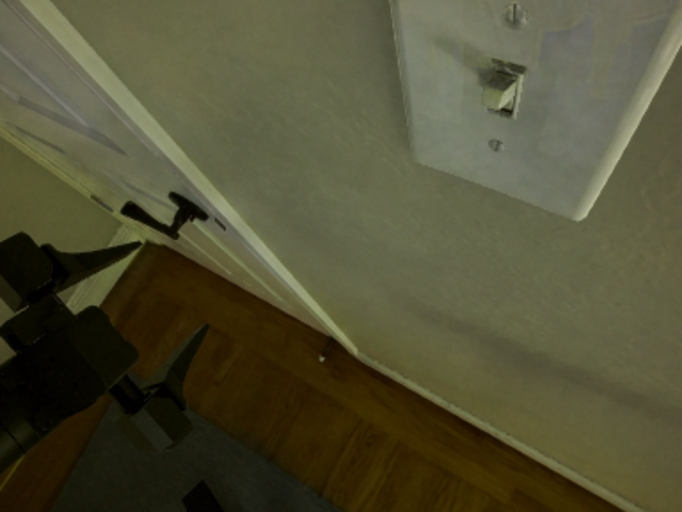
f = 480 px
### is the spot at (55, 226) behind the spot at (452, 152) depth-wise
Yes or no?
Yes.

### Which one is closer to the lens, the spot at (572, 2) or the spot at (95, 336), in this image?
spot at (572, 2)

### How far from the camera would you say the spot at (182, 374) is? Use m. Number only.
0.375

